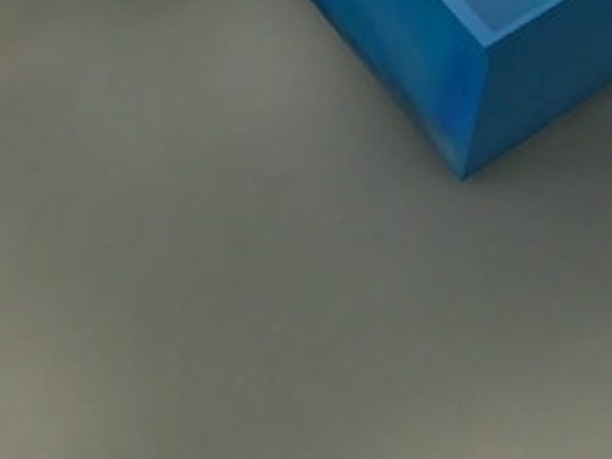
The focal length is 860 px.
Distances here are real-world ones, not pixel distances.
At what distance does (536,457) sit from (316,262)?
5.16 inches

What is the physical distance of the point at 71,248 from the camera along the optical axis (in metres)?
0.414

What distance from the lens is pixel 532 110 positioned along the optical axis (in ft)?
1.269

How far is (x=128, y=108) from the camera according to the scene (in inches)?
17.32

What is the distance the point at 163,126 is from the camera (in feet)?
1.426

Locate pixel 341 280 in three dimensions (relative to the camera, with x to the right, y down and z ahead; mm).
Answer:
(17, 24, 398)

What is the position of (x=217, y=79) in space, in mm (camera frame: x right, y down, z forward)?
(-44, -77, 443)

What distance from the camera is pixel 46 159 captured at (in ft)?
1.418

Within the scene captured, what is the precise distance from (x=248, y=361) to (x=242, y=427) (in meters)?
0.029

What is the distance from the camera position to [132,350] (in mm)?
393

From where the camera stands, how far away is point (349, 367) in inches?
15.08

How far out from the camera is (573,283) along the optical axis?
390mm

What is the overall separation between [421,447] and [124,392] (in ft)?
0.430

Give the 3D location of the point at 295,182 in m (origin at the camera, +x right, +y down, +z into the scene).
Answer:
(-0.004, -0.023, 0.419)

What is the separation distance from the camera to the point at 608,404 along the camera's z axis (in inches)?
14.49

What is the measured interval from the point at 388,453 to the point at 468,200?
12.5cm
